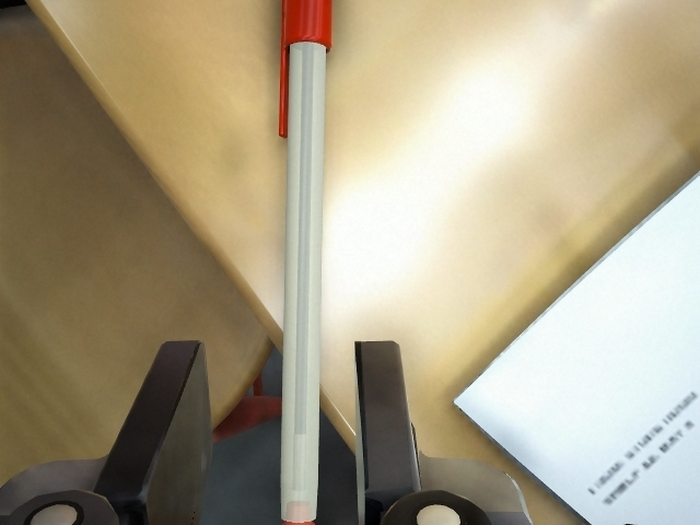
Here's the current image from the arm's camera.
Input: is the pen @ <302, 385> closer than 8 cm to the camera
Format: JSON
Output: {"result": false}
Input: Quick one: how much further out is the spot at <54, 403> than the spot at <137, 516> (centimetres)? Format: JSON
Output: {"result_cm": 39.1}
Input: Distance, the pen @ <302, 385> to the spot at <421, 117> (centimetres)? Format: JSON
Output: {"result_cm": 6.7}
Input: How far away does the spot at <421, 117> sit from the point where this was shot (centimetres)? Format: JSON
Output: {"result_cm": 17.2}
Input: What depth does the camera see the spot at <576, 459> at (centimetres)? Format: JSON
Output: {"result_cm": 16.0}
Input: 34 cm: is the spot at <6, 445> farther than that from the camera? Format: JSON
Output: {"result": true}
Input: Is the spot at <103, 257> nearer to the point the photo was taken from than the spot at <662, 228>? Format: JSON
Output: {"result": false}
